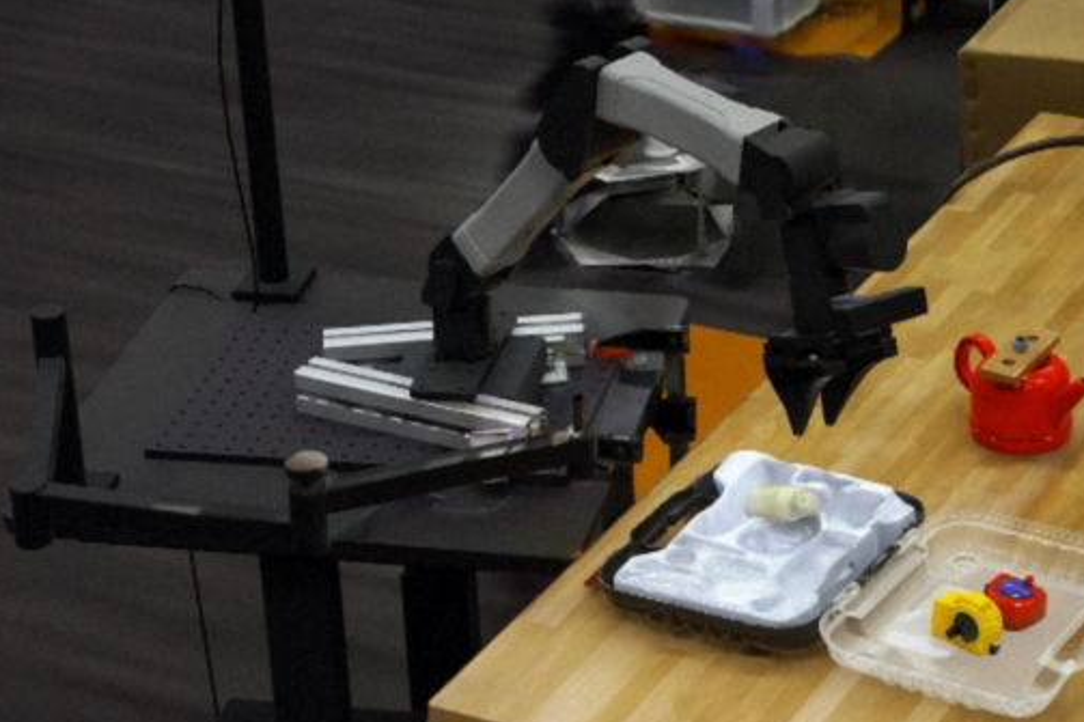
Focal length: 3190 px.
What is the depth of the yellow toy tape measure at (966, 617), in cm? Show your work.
True size ≈ 5.6 cm
Edges: (964, 650), (969, 592)
Size in pixels = √((969 − 964)² + (650 − 592)²) = 58 px
Distance = focal length × true size ÷ size in pixels = 3190 × 5.6 ÷ 58 = 308.0 cm
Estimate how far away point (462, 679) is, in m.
2.920
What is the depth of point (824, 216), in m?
2.888
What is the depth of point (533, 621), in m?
3.007
